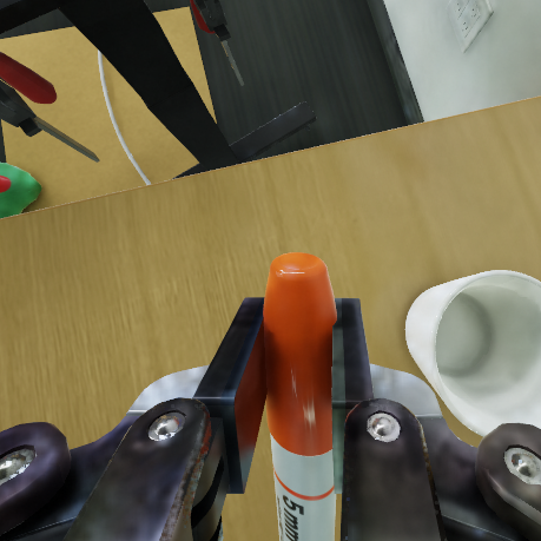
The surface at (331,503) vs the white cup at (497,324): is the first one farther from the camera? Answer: No.
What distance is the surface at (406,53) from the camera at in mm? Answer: 861 millimetres.
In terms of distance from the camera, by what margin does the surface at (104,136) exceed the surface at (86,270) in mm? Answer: 786 millimetres.
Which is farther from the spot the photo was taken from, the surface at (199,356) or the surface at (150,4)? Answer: The surface at (150,4).
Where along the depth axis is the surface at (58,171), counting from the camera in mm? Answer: 1110 millimetres.
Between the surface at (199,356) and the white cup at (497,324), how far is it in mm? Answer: 236 millimetres.
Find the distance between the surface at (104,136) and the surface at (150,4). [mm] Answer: 479 millimetres.
